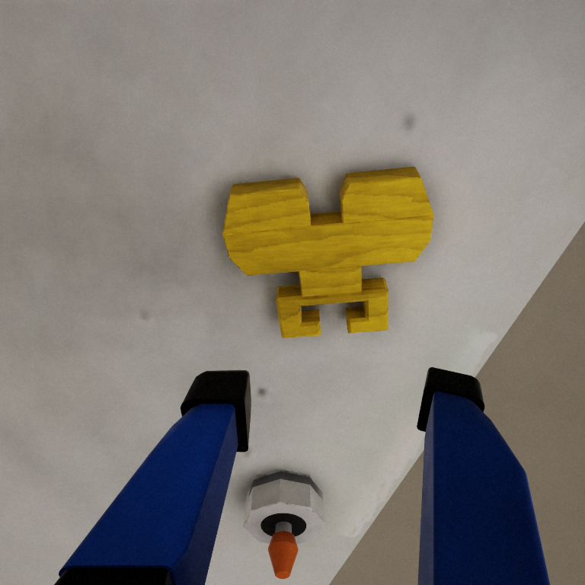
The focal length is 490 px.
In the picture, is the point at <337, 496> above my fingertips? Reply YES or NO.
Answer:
NO.
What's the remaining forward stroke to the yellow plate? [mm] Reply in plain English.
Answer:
Looks like 28 millimeters.
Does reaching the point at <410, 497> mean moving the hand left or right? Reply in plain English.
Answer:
Easy: right.
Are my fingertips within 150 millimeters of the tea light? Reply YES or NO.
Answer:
YES
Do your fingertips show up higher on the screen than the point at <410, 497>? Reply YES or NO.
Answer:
YES.
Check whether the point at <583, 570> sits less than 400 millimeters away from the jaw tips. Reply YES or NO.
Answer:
YES
